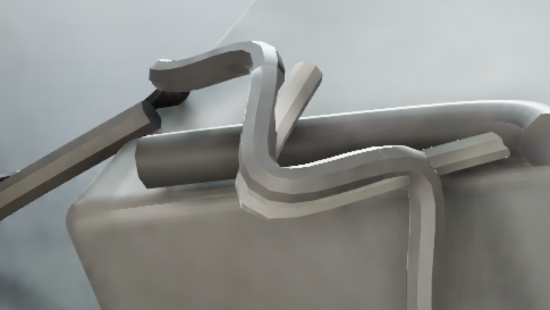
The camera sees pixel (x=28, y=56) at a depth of 0.52 m.
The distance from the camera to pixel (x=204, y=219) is 0.34 m.
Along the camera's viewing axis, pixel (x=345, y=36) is 0.38 m out.
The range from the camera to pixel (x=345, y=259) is 0.34 m.
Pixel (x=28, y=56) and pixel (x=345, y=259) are 0.21 m apart.
